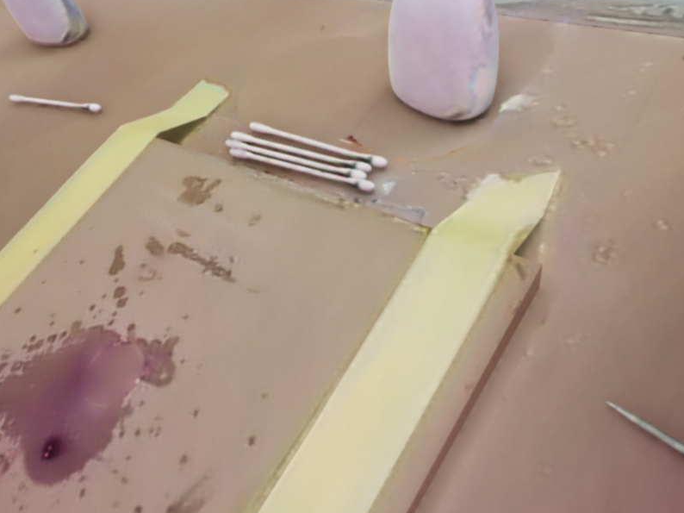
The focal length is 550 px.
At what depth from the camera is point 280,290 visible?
0.18 meters

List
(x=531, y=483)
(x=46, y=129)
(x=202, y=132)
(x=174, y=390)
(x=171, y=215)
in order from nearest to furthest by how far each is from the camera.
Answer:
1. (x=531, y=483)
2. (x=174, y=390)
3. (x=171, y=215)
4. (x=202, y=132)
5. (x=46, y=129)

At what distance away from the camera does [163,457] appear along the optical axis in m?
0.15

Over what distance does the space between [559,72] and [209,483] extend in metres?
0.21

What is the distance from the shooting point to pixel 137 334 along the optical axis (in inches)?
7.09

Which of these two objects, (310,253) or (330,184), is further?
(330,184)

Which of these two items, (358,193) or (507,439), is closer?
(507,439)

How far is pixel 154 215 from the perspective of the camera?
0.21m

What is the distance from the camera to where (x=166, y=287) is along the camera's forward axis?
7.44 inches

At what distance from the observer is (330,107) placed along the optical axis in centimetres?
25.0

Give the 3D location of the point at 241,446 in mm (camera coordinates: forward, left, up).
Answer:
(151, 28, -52)

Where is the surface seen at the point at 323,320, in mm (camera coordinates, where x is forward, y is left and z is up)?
(168, 6, -20)

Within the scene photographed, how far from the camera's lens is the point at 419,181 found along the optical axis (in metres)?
0.21

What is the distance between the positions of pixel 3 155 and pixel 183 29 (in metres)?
0.13

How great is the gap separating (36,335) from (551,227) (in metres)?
0.18

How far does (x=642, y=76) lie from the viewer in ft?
0.73

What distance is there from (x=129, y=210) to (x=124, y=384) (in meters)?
0.08
